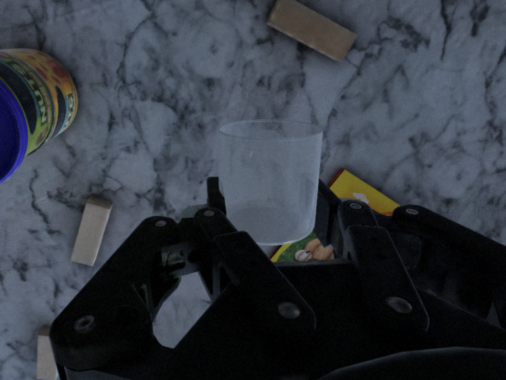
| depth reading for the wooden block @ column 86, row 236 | 35 centimeters |
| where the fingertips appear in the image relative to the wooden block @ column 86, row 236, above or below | Above |
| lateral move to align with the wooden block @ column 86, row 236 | Left by 15 centimeters |
